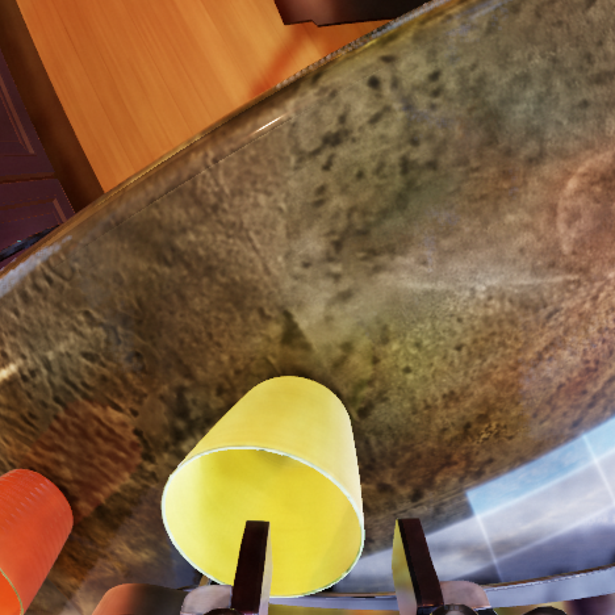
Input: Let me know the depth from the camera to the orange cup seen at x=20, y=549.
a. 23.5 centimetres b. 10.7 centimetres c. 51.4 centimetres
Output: a
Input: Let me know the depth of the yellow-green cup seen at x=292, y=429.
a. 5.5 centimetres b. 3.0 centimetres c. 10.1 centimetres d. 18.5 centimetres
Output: d
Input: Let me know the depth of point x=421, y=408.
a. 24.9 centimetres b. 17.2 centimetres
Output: a
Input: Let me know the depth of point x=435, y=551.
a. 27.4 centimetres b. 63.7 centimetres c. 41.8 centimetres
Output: a
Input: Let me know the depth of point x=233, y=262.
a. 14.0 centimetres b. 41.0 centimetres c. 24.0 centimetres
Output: c
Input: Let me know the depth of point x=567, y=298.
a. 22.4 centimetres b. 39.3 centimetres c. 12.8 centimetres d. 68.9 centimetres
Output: a
